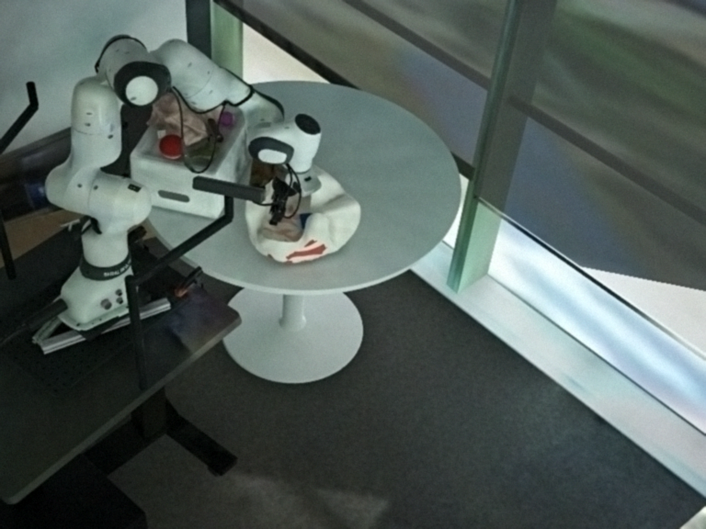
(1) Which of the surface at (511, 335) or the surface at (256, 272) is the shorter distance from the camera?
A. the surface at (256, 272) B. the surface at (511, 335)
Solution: A.
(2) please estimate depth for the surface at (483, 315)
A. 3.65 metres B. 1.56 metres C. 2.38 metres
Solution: A.
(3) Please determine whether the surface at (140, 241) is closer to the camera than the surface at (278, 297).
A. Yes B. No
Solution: A.
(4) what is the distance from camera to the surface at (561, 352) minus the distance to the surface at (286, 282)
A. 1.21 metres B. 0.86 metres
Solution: B.
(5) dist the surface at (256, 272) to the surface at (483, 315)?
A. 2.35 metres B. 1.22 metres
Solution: B.
